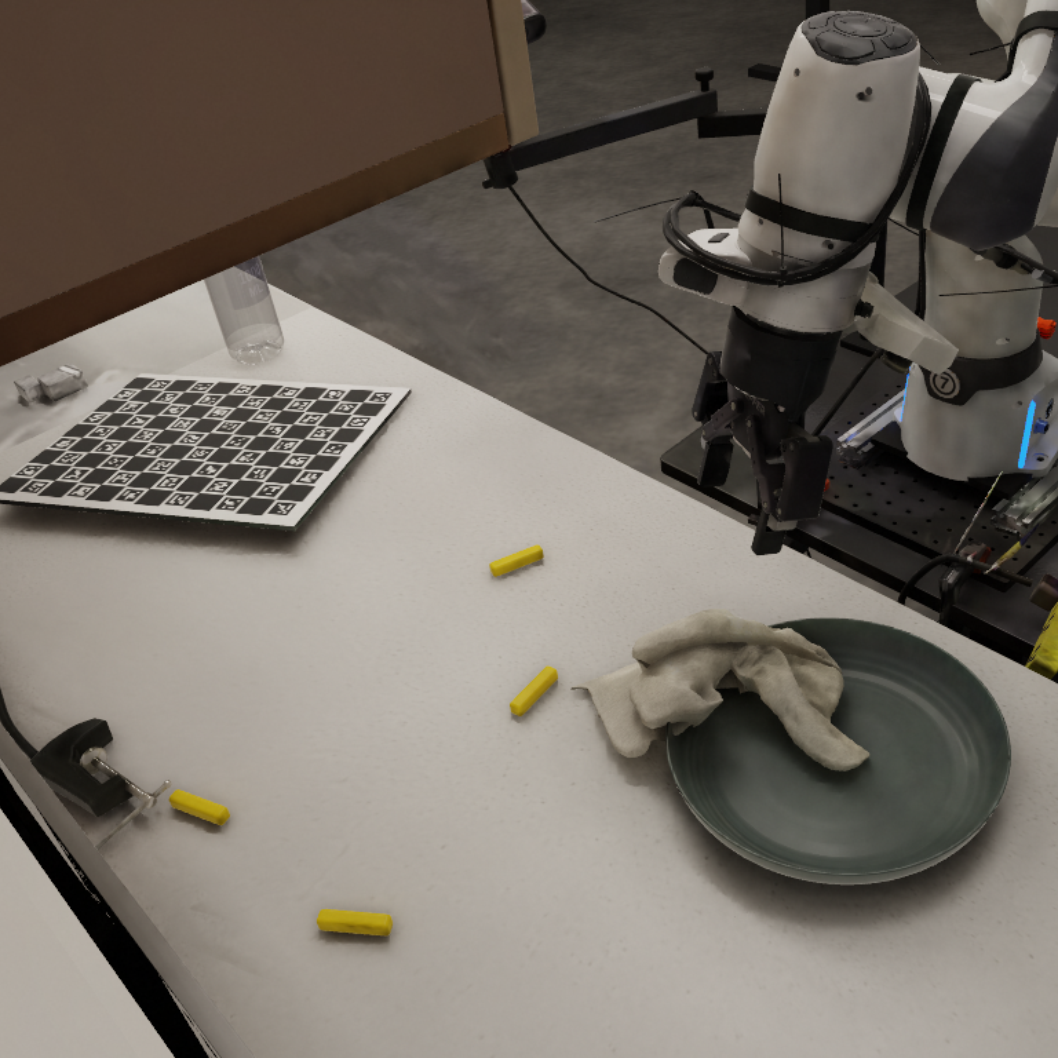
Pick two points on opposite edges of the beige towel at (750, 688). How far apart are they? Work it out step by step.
Physical size ≈ 20.2 cm
Opposite edges: (595, 678), (841, 694)
Size in the image = √((841 − 595)² + (694 − 678)²) = 247 px
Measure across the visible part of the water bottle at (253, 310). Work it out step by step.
Physical size ≈ 7.1 cm
Opposite edges: (218, 323), (273, 304)
Size in the image = √((273 − 218)² + (323 − 304)²) = 58 px
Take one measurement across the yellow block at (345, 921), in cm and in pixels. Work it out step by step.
Physical size ≈ 5.3 cm
Opposite edges: (317, 919), (392, 925)
Size in the image = √((392 − 317)² + (925 − 919)²) = 75 px
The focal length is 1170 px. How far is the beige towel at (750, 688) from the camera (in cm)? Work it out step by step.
Depth = focal length × physical size ÷ size in the image = 1170 × 20.2 ÷ 247 = 95.7 cm
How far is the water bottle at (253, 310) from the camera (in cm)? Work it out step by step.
Depth = focal length × physical size ÷ size in the image = 1170 × 7.1 ÷ 58 = 143.2 cm
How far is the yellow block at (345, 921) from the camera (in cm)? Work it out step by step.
Depth = focal length × physical size ÷ size in the image = 1170 × 5.3 ÷ 75 = 82.7 cm
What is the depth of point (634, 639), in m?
1.015
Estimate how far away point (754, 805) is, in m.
0.856
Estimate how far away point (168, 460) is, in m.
1.283
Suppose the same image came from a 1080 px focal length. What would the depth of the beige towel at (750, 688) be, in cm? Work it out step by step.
Depth = focal length × physical size ÷ size in the image = 1080 × 20.2 ÷ 247 = 88.3 cm
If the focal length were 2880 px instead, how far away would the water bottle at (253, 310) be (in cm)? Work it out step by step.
Depth = focal length × physical size ÷ size in the image = 2880 × 7.1 ÷ 58 = 352.6 cm
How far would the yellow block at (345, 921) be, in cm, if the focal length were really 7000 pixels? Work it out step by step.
Depth = focal length × physical size ÷ size in the image = 7000 × 5.3 ÷ 75 = 494.7 cm
